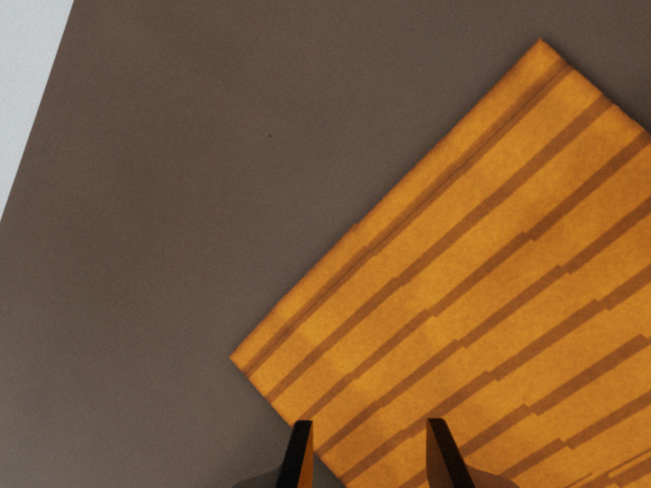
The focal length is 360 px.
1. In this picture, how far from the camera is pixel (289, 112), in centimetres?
23.9
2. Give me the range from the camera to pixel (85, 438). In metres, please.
0.404
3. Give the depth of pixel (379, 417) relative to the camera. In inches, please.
10.0
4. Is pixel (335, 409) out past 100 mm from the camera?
yes
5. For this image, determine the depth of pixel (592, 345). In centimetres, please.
19.0
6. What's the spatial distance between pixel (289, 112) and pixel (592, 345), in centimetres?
22.6
